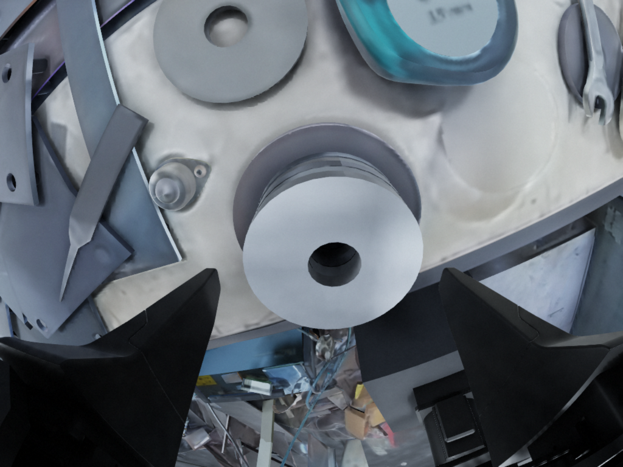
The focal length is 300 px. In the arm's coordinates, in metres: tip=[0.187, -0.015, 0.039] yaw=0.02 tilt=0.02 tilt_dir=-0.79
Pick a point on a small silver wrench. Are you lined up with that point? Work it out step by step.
Small silver wrench: pixel (595, 85)
Spot straight below the gripper: (325, 222)
Gap right in the picture ≈ 0.162 m
Gap up in the picture ≈ 0.095 m
Picture right, in the arm's axes = (cos(yaw), sin(yaw)) = (cos(0.02), sin(0.02)) = (1.000, 0.020)
Picture up, in the arm's axes = (-sin(yaw), cos(yaw)) = (-0.020, 1.000)
Move = gap right × picture right + gap up × picture up = 0.162 × (1.000, 0.020) + 0.095 × (-0.020, 1.000) = (0.160, 0.098) m
New position = tip + move = (0.187, -0.015) + (0.160, 0.098) = (0.347, 0.083) m
Distance to move = √(0.160² + 0.098²) = 0.188 m
Lined up (within 0.02 m)? 0.188 ≥ 0.02, so no
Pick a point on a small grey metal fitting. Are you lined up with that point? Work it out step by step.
Small grey metal fitting: pixel (188, 174)
Spot straight below the gripper: (325, 222)
Gap right in the picture ≈ -0.070 m
Gap up in the picture ≈ 0.026 m
Picture right, in the arm's axes = (cos(yaw), sin(yaw)) = (cos(0.02), sin(0.02)) = (1.000, 0.020)
Picture up, in the arm's axes = (-sin(yaw), cos(yaw)) = (-0.020, 1.000)
Move = gap right × picture right + gap up × picture up = -0.070 × (1.000, 0.020) + 0.026 × (-0.020, 1.000) = (-0.071, 0.025) m
New position = tip + move = (0.187, -0.015) + (-0.071, 0.025) = (0.116, 0.010) m
Distance to move = √((-0.071)² + 0.025²) = 0.075 m
Lined up (within 0.02 m)? 0.075 ≥ 0.02, so no
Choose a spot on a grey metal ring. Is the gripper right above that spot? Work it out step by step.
Grey metal ring: pixel (283, 25)
Spot straight below the gripper: (325, 222)
Gap right in the picture ≈ -0.019 m
Gap up in the picture ≈ 0.096 m
Picture right, in the arm's axes = (cos(yaw), sin(yaw)) = (cos(0.02), sin(0.02)) = (1.000, 0.020)
Picture up, in the arm's axes = (-sin(yaw), cos(yaw)) = (-0.020, 1.000)
Move = gap right × picture right + gap up × picture up = -0.019 × (1.000, 0.020) + 0.096 × (-0.020, 1.000) = (-0.021, 0.096) m
New position = tip + move = (0.187, -0.015) + (-0.021, 0.096) = (0.166, 0.081) m
Distance to move = √((-0.021)² + 0.096²) = 0.098 m
Lined up (within 0.02 m)? 0.098 ≥ 0.02, so no
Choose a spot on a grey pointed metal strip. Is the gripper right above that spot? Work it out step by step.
Grey pointed metal strip: pixel (113, 137)
Spot straight below the gripper: (325, 222)
Gap right in the picture ≈ -0.111 m
Gap up in the picture ≈ 0.052 m
Picture right, in the arm's axes = (cos(yaw), sin(yaw)) = (cos(0.02), sin(0.02)) = (1.000, 0.020)
Picture up, in the arm's axes = (-sin(yaw), cos(yaw)) = (-0.020, 1.000)
Move = gap right × picture right + gap up × picture up = -0.111 × (1.000, 0.020) + 0.052 × (-0.020, 1.000) = (-0.112, 0.050) m
New position = tip + move = (0.187, -0.015) + (-0.112, 0.050) = (0.075, 0.035) m
Distance to move = √((-0.112)² + 0.050²) = 0.123 m
Lined up (within 0.02 m)? 0.123 ≥ 0.02, so no
